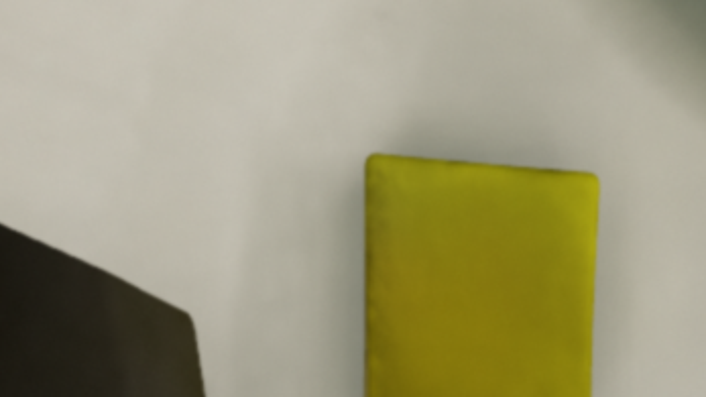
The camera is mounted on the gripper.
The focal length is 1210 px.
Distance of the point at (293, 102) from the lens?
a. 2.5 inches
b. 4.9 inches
b
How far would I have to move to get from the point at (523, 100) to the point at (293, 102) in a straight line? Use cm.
2.4 centimetres
